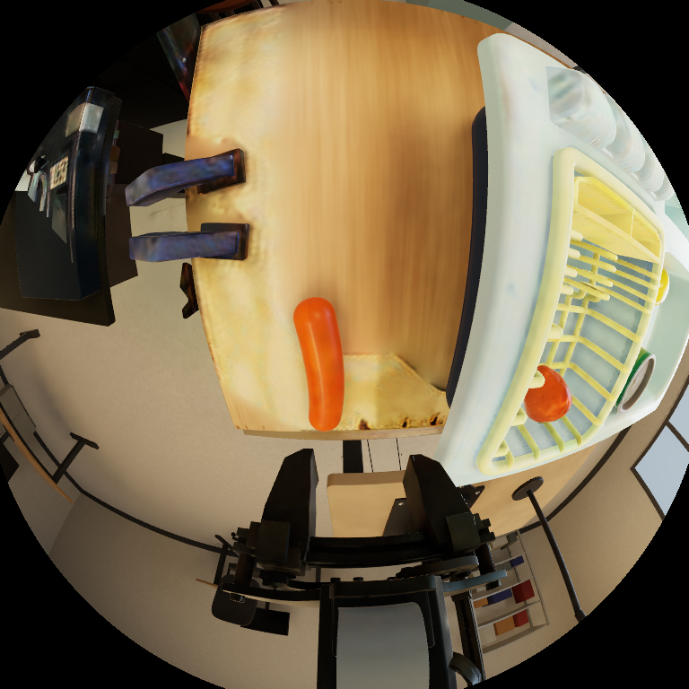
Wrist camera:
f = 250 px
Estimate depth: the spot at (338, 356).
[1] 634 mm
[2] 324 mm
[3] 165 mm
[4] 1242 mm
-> 3
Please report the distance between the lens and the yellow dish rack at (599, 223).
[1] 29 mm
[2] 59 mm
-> 2
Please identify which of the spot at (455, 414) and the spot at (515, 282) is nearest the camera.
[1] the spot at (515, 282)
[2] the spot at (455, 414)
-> 1
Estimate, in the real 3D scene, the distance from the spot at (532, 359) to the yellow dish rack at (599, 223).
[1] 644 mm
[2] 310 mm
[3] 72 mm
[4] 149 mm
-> 3
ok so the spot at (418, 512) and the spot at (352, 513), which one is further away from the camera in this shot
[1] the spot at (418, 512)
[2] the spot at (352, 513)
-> 2
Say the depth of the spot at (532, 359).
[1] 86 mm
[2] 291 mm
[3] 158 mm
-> 1
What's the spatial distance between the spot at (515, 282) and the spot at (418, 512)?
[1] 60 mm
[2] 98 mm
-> 2
